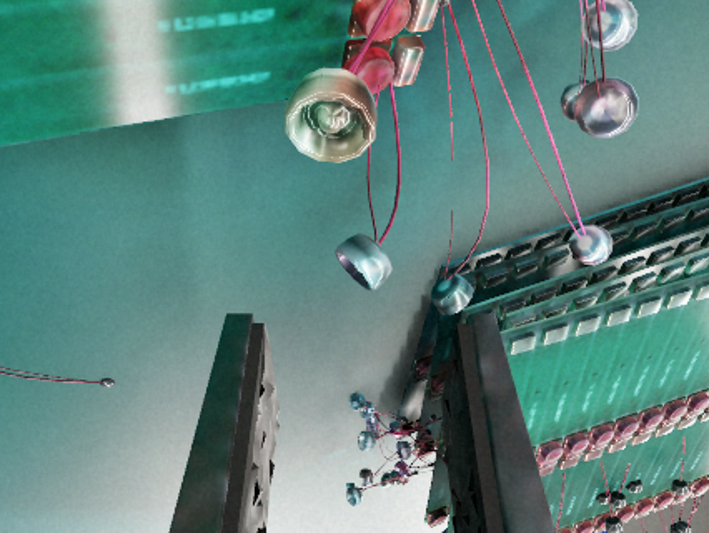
Is the green board @ (25, 94) positioned less than 3 cm from the arm's fingertips? True or false?
Answer: false
What distance is point (495, 44) from the camera at? Report lengths in cm. Number only.
Answer: 12.2
If I wanted my jaws lined up with point (77, 452), how far would I slide sideways? Report lengths in cm.
Answer: left by 8.9
How far laterally do the gripper fingers have to travel to be aligned with point (328, 207)? Report lengths in cm.
Answer: left by 0.7
Lateral shift needed to align the end effector with point (495, 44)? Report lengths in cm.
Answer: right by 2.6
